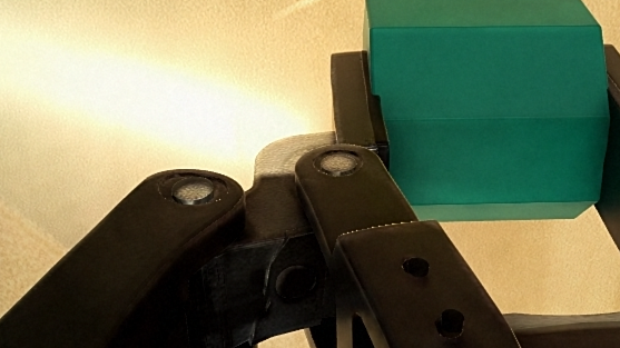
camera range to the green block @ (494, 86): 14.2 cm
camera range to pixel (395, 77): 14.3 cm
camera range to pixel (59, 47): 22.3 cm
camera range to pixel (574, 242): 25.4 cm
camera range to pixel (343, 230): 10.6 cm
